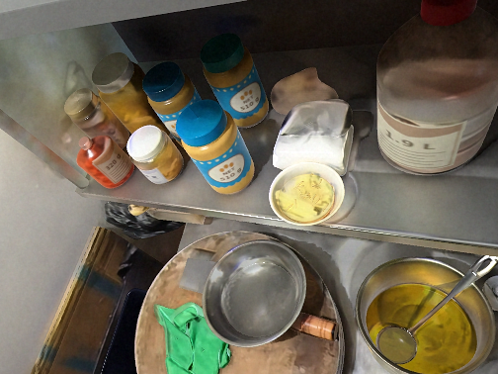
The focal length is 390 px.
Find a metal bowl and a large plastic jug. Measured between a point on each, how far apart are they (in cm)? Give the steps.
Metal bowl: at (261, 299), depth ≈ 75.2 cm
Large plastic jug: at (433, 107), depth ≈ 45.1 cm
Offset across the image ≈ 33.7 cm
Depth offset = 75.2 - 45.1 = 30.1 cm
Distance = √(offset across the image² + depth offset²) = √(33.7² + 30.1²) = 45.2 cm
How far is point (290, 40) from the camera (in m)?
0.79
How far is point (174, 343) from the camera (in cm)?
80.2
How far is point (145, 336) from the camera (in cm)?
84.3
